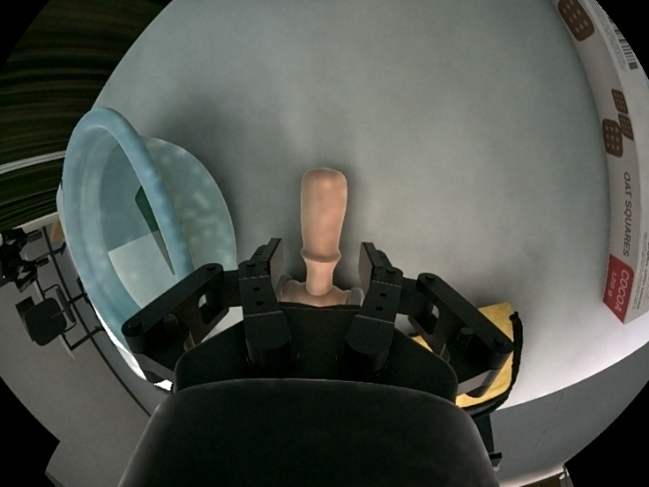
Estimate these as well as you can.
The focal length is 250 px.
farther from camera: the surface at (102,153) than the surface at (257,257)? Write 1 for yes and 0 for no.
1
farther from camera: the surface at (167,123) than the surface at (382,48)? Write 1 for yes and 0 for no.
1
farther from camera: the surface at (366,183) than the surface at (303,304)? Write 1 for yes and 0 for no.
1
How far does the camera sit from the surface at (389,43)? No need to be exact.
0.13 m.
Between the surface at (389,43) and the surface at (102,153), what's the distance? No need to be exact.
Looks like 0.28 m.
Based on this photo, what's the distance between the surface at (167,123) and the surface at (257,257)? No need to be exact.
Approximately 0.20 m.
